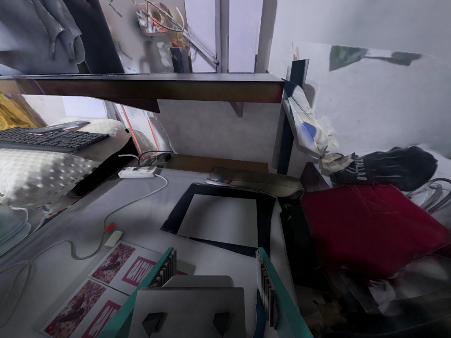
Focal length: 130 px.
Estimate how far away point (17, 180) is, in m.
0.326
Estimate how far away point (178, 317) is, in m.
0.032
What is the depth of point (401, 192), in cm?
30.5
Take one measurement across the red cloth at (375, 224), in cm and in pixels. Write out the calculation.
Real span ≈ 19.1 cm
Edges: (369, 187), (386, 278)
Span in pixels = √((386 - 369)² + (278 - 187)²) = 93 px
